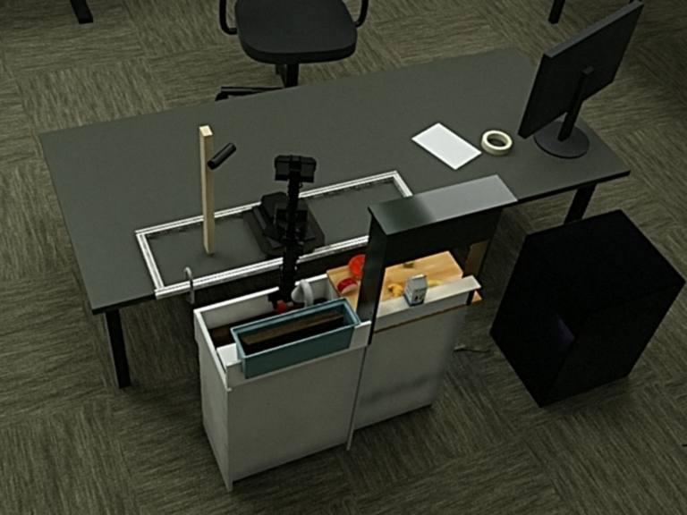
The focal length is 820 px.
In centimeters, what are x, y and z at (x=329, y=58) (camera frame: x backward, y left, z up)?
(-328.6, 5.5, 79.4)

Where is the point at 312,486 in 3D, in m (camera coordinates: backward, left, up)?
(-2.515, 0.094, -0.700)

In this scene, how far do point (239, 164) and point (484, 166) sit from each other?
0.82 metres

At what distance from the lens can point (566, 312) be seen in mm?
2499

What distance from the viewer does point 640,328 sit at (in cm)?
264.3

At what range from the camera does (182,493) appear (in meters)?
2.46

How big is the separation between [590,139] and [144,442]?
6.056 ft

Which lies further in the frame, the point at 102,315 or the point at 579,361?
the point at 102,315

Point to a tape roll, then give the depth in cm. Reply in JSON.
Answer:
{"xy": [488, 147], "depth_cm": 283.6}

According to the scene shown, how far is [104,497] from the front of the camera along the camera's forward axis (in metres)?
2.43

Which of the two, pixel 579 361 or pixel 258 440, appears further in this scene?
pixel 579 361

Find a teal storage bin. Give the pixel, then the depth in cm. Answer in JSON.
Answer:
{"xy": [287, 350], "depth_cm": 200.7}

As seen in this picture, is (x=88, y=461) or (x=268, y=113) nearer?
(x=88, y=461)

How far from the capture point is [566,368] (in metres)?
2.63

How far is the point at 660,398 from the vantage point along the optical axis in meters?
2.86

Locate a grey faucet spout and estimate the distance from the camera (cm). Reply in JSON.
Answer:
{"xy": [306, 295], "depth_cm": 204.6}

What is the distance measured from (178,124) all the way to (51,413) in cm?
102.6

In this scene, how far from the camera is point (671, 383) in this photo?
2.91 metres

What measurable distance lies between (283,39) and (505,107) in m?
0.93

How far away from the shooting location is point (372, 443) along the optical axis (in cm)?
263.7
